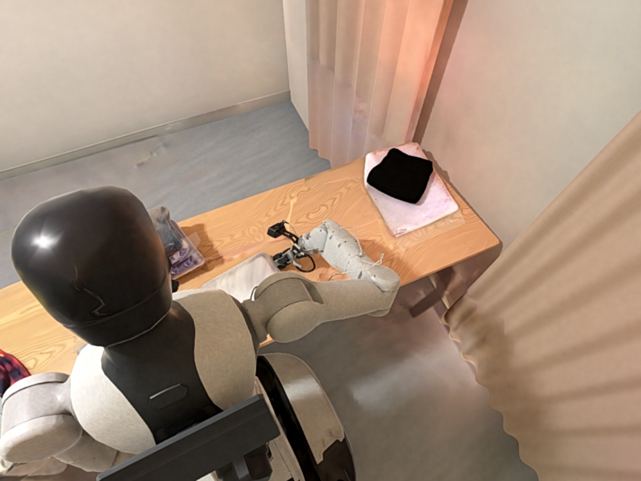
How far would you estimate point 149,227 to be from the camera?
1.784 feet

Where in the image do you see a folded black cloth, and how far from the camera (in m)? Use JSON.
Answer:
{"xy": [399, 166], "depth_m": 1.520}

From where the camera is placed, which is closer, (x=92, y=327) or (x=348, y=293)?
(x=92, y=327)

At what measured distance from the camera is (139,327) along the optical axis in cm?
50.4

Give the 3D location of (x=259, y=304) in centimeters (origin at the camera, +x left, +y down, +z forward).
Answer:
(12.5, 13.1, 75.9)

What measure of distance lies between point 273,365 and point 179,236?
701 millimetres

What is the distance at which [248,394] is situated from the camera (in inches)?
27.90

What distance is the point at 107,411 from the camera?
0.592 meters

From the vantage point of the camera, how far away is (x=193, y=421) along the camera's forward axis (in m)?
0.641

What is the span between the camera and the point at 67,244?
1.367 feet

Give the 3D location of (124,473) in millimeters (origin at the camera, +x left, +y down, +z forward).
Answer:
(304, 362, 577)

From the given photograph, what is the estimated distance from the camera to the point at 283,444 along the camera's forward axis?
116.5cm

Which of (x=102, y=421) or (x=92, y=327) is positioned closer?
(x=92, y=327)

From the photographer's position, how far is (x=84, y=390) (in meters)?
0.600

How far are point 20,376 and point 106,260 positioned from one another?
1.091 metres

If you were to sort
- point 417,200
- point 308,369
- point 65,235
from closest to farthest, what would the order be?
point 65,235, point 417,200, point 308,369

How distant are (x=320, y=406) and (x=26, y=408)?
1091 millimetres

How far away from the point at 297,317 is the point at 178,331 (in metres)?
0.229
